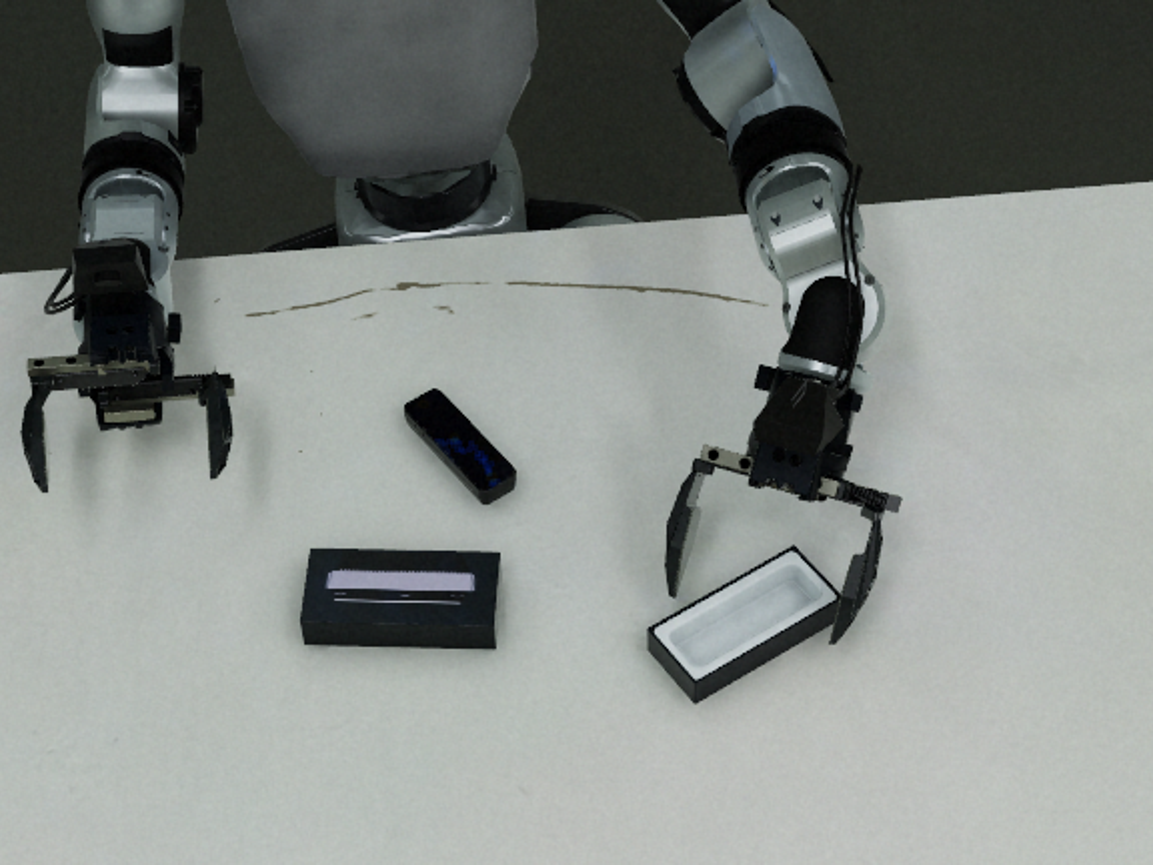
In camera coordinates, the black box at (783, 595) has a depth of 1.51 m.
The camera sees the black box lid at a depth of 1.50 m.
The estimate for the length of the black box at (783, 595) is 0.11 m.
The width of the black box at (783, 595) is 0.05 m.
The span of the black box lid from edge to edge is 0.06 m.
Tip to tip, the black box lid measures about 0.11 m.
